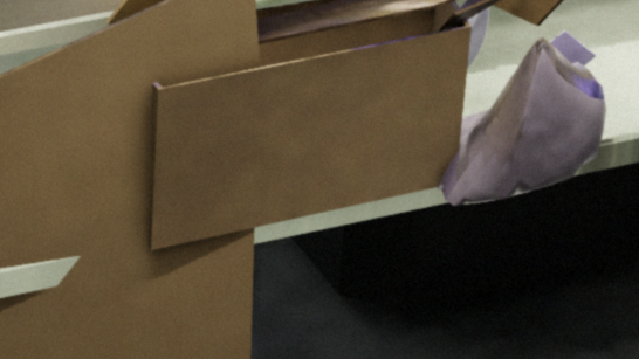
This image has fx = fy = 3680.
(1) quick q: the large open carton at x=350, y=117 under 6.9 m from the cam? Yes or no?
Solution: Yes
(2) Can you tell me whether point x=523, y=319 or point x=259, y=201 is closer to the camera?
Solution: point x=259, y=201
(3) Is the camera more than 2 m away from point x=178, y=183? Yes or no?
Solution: Yes
